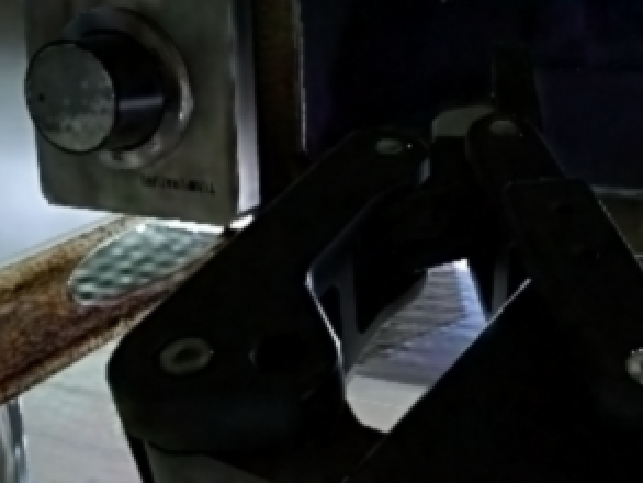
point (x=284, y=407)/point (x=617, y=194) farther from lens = Point (x=617, y=194).
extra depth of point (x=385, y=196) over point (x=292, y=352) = 2.3 cm.
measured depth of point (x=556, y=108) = 28.8 cm.
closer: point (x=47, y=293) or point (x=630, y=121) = Point (x=630, y=121).
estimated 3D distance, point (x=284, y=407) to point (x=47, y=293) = 35.5 cm.
